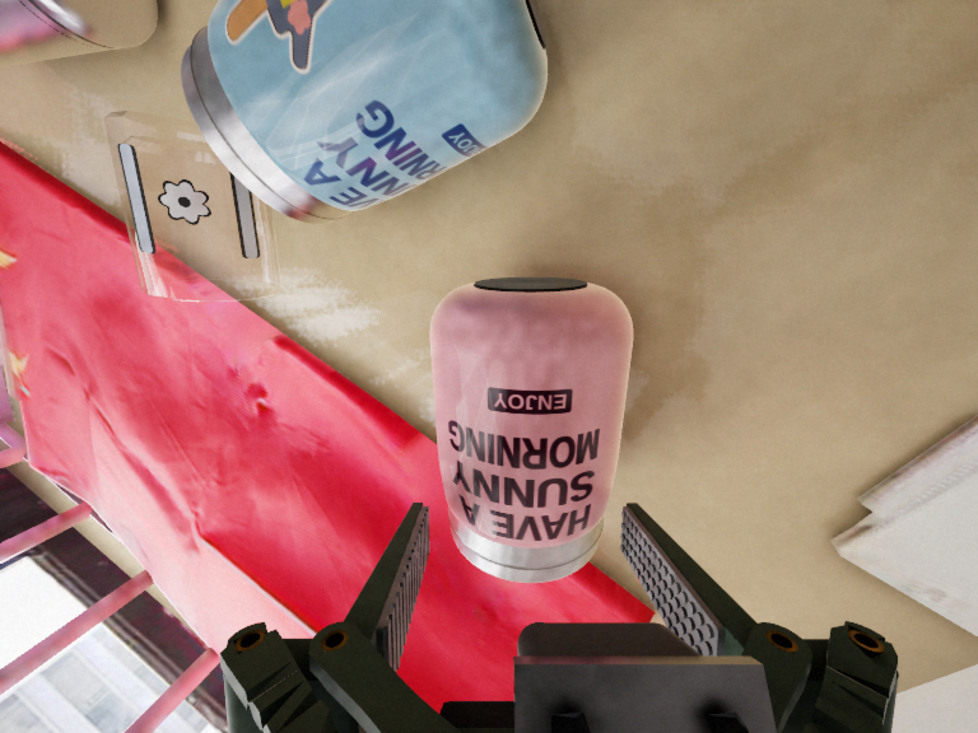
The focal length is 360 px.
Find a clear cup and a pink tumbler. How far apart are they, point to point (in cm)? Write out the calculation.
Clear cup: pixel (222, 238), depth ≈ 18.7 cm
Pink tumbler: pixel (506, 503), depth ≈ 13.4 cm
Difference in the image plane ≈ 18.9 cm
Depth difference = 18.7 - 13.4 = 5.3 cm
Distance = sqrt(difference in the image plane^2 + depth difference^2) = sqrt(18.9^2 + 5.3^2) = 19.6 cm
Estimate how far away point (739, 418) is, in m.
0.174
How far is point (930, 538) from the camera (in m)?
0.154
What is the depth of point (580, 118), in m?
0.157
